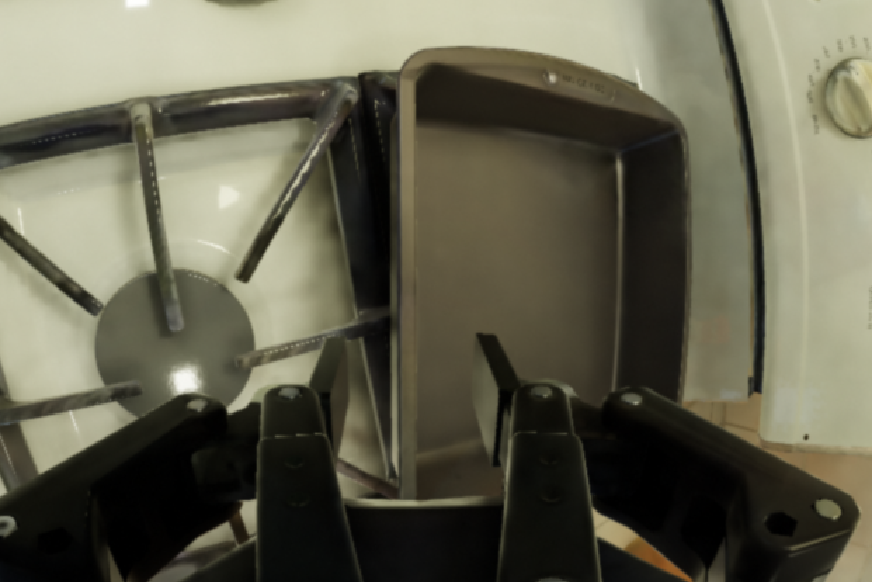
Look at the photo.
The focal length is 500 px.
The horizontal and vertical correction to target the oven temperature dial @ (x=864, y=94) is 280mm to the right and 113mm up.
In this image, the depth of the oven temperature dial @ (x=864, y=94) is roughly 198mm.
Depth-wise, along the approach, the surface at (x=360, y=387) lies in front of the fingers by 141mm.
